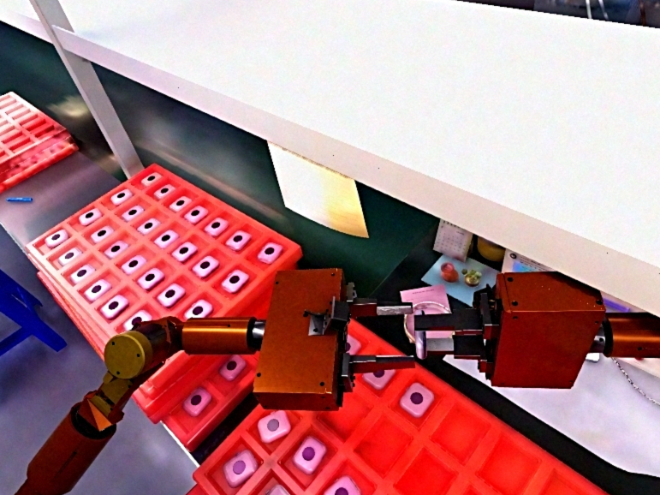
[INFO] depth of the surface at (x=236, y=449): 695 mm
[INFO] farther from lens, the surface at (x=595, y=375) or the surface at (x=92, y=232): the surface at (x=92, y=232)
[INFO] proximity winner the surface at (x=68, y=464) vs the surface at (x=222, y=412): the surface at (x=68, y=464)
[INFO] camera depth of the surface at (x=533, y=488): 595 mm
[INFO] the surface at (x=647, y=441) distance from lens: 637 mm
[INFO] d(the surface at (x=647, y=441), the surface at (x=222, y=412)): 611 mm
